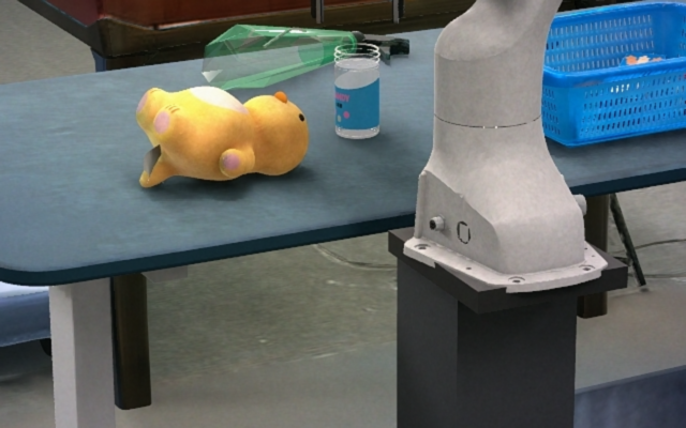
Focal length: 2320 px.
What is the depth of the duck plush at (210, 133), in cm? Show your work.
Physical span ~ 18.4 cm
Edge pixels: (149, 137), (307, 129)
Span in pixels = sqrt((307 - 149)**2 + (137 - 129)**2) = 158 px
Depth = focal length * physical span / span in pixels = 2320 * 18.4 / 158 = 270.2 cm
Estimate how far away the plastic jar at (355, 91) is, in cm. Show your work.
Physical span ~ 5.4 cm
Edge pixels: (334, 91), (379, 91)
Span in pixels = 379 - 334 = 45 px
Depth = focal length * physical span / span in pixels = 2320 * 5.4 / 45 = 278.4 cm
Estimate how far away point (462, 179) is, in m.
2.334
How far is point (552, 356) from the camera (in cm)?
241.6
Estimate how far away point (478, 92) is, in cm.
231.7
